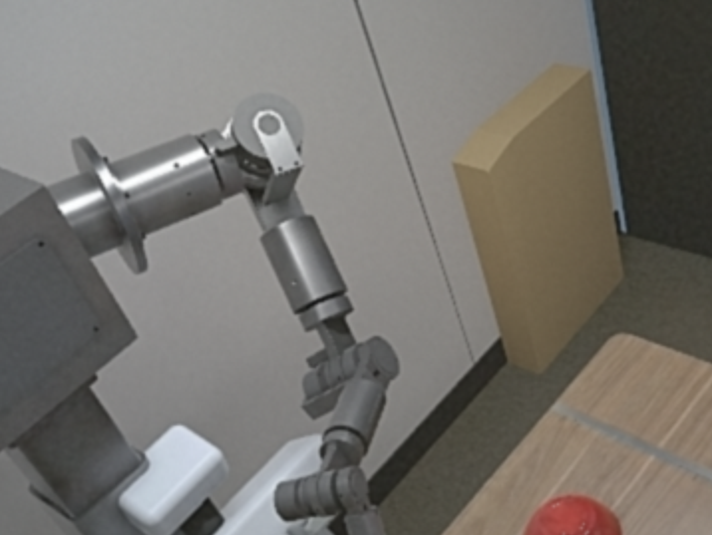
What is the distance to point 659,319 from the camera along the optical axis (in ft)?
10.016

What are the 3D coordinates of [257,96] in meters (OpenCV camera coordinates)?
(-0.146, -0.260, 1.600)

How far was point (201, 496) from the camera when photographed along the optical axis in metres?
1.699

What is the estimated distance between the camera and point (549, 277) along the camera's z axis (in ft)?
9.586

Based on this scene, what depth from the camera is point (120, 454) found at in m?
1.656

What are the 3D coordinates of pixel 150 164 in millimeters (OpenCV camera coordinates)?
(-300, -151, 1568)

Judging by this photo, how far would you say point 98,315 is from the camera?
1.545 meters

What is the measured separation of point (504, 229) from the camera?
8.844 ft

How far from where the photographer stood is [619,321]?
10.171 ft

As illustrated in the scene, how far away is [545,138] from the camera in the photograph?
2727 millimetres

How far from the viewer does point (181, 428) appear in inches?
68.58
